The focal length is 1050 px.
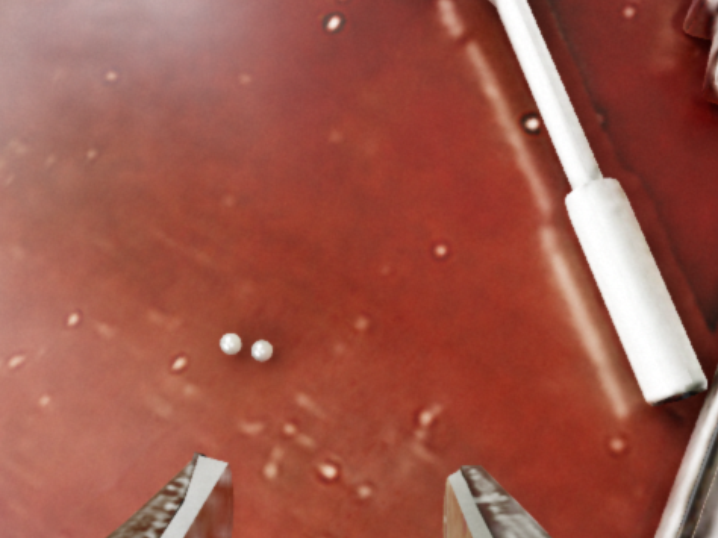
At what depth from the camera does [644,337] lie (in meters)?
0.22

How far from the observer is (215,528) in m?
0.13

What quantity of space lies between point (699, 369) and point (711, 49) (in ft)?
0.27

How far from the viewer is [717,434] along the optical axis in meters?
0.22

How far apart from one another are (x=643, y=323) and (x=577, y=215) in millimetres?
28

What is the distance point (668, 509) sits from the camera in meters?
0.22

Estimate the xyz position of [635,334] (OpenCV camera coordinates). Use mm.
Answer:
(57, 14, 223)

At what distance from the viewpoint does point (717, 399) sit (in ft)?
0.74

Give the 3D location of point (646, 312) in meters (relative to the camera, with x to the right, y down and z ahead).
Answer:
(0.059, 0.009, 0.222)

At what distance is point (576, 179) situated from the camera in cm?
23.7

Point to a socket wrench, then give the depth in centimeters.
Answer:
(624, 259), 22.5 centimeters

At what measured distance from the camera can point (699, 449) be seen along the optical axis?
222 millimetres

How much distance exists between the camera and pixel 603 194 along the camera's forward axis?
0.754 ft
